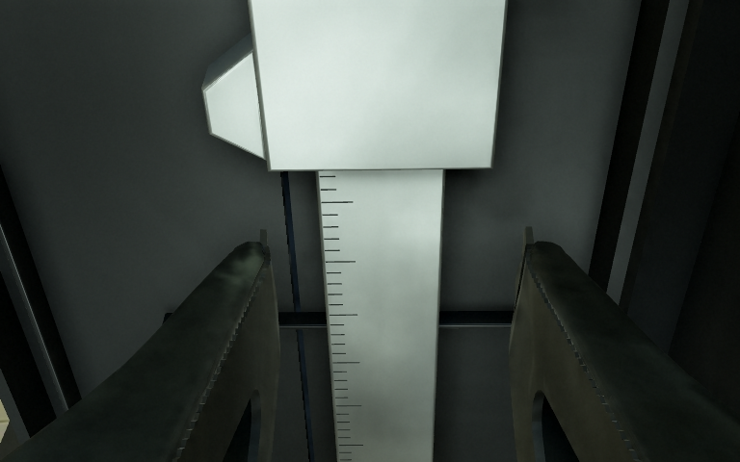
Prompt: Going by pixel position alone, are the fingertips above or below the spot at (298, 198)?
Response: Below

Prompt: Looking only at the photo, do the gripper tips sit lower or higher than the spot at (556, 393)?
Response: Higher

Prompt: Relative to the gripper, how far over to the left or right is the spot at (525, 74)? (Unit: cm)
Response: Right 1.6 centimeters

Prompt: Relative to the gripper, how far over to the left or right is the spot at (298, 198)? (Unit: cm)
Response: Left 1.3 centimeters

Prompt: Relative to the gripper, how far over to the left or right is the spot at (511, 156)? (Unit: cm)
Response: Right 1.5 centimeters

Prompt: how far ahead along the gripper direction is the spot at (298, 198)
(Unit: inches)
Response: 0.4 inches

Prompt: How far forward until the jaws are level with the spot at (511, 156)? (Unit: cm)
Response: 1.1 centimeters

